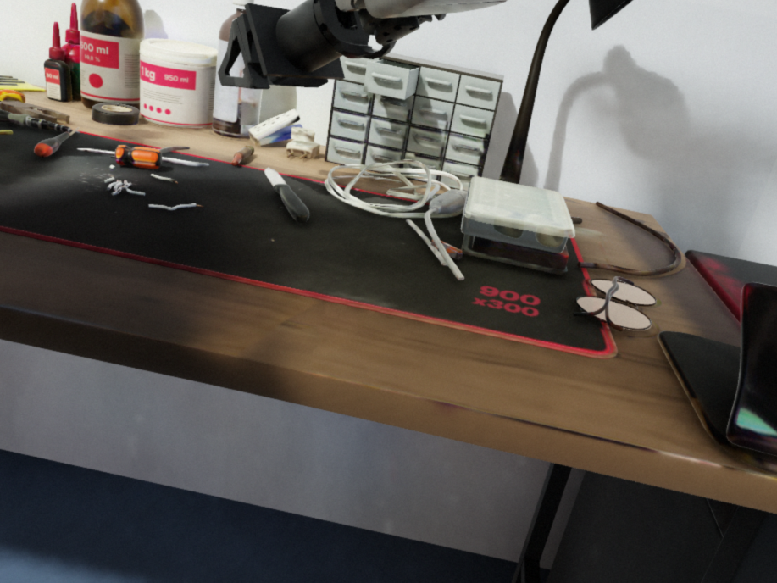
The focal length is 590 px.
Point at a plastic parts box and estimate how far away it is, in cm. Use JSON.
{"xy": [531, 209], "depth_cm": 60.7}
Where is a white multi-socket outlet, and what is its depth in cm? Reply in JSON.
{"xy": [280, 129], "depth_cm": 84.6}
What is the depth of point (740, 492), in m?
0.354
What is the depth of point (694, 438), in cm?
37.1
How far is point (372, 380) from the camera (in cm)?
36.5
